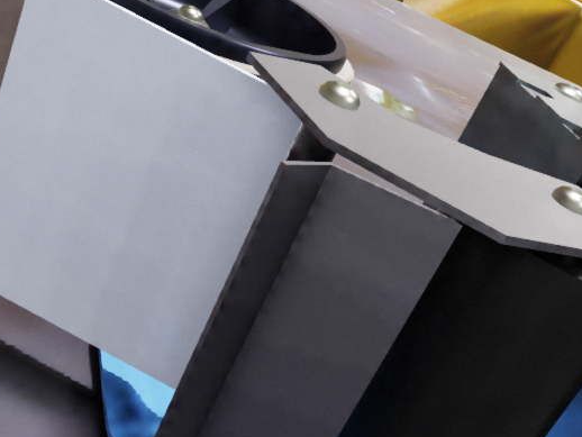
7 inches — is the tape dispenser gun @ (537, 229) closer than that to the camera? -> Yes
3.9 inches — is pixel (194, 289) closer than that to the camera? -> No
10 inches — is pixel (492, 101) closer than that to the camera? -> Yes
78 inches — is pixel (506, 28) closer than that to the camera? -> Yes
